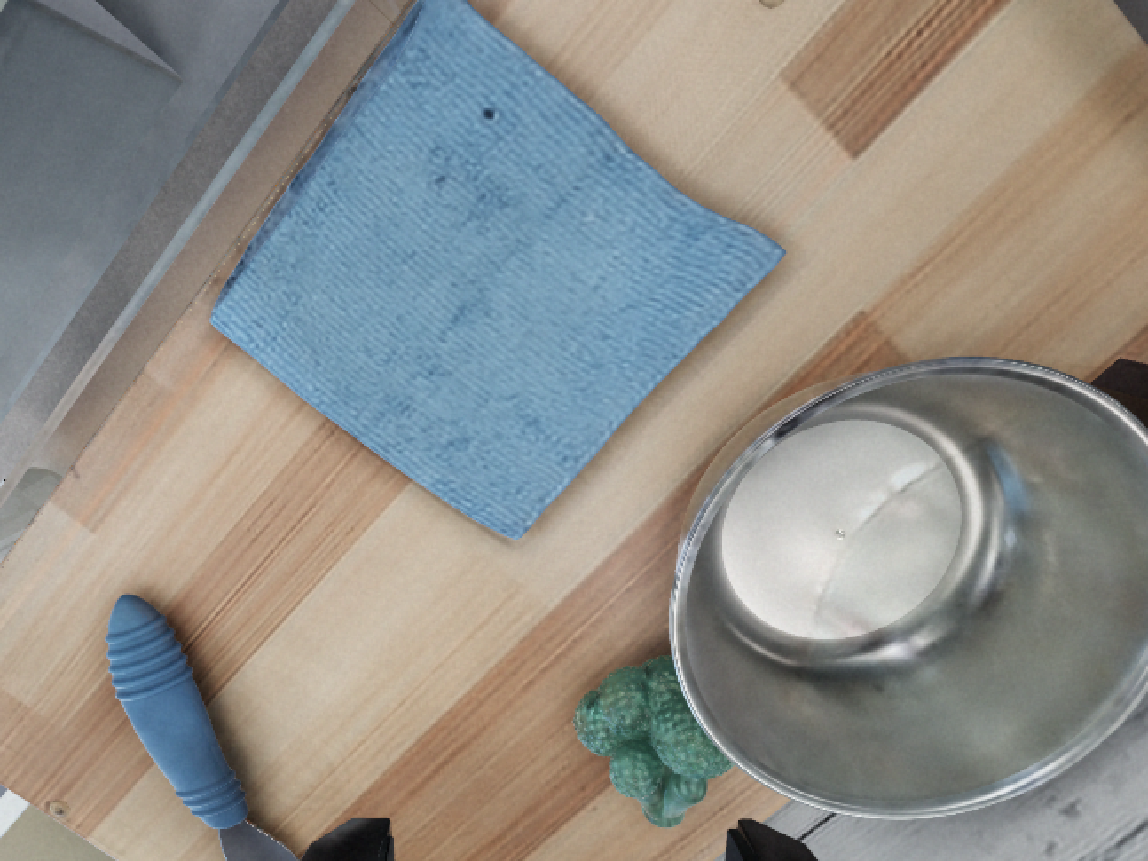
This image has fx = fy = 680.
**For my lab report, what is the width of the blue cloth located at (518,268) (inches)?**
4.3 inches

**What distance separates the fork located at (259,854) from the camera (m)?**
0.242 metres

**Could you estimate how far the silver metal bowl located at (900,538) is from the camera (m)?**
0.207 metres

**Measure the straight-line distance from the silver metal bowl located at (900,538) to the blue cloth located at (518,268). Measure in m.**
0.140 metres

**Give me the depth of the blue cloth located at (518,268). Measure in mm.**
181 millimetres

